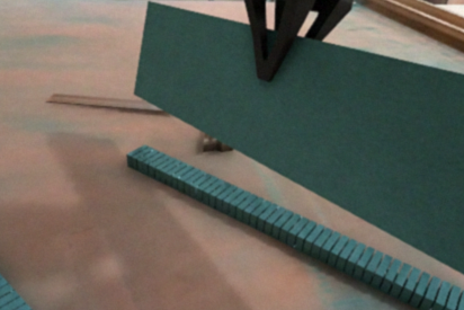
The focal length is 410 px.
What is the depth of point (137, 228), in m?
0.389
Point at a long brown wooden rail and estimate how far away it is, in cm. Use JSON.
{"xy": [429, 18], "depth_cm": 104.3}
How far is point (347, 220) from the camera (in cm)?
42.6
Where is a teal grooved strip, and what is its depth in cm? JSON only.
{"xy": [346, 260], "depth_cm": 36.0}
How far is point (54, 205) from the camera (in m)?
0.404
